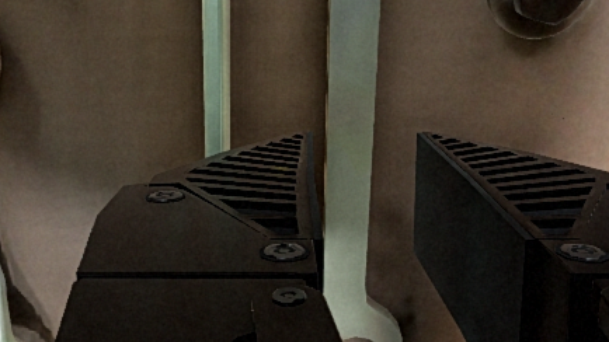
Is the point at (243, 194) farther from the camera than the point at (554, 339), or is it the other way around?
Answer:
The point at (243, 194)
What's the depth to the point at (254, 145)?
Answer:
0.121 metres
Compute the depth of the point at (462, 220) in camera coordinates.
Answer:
0.100 metres
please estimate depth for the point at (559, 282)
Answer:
0.065 metres
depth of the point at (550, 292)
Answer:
0.068 metres
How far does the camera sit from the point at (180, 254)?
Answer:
0.067 metres
